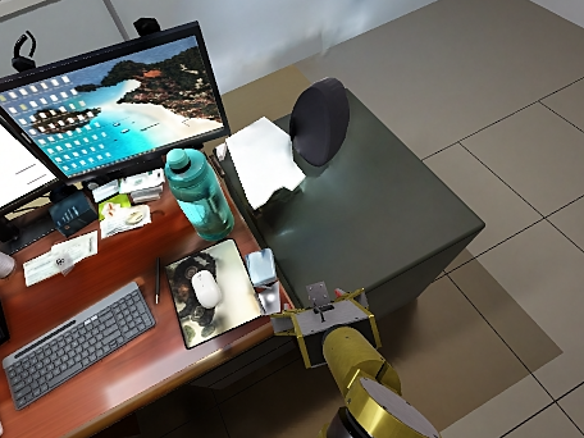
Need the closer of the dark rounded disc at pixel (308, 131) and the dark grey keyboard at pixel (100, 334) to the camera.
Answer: the dark grey keyboard
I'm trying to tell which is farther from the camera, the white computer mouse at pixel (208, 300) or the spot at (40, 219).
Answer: the spot at (40, 219)
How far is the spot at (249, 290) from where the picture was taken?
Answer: 807 mm
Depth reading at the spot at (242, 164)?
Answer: 1018 mm
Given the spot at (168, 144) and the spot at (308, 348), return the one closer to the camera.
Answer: the spot at (308, 348)
